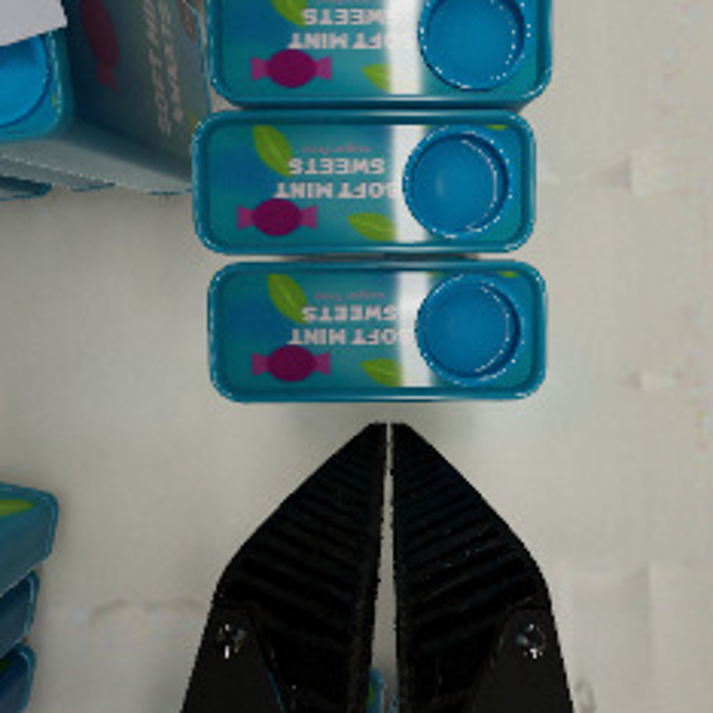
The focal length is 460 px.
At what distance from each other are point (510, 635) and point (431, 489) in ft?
0.098

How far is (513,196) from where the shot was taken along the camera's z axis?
4.09 inches

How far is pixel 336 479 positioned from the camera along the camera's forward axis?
0.113m

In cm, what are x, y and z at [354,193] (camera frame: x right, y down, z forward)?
(0.2, -4.5, 11.0)

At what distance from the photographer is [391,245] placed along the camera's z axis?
0.110 m

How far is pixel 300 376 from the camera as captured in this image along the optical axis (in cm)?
12.3

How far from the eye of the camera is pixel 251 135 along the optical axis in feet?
0.356

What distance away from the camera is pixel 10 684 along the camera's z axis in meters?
0.261

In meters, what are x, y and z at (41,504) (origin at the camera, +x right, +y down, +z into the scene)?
(-0.135, 0.054, 0.246)

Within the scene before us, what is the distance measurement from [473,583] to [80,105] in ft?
0.466

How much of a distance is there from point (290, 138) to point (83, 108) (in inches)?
2.20

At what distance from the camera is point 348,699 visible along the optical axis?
0.267ft

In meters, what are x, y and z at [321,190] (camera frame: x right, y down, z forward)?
(-0.007, -0.046, 0.110)

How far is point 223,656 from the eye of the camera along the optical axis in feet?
0.286

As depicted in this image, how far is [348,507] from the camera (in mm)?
106
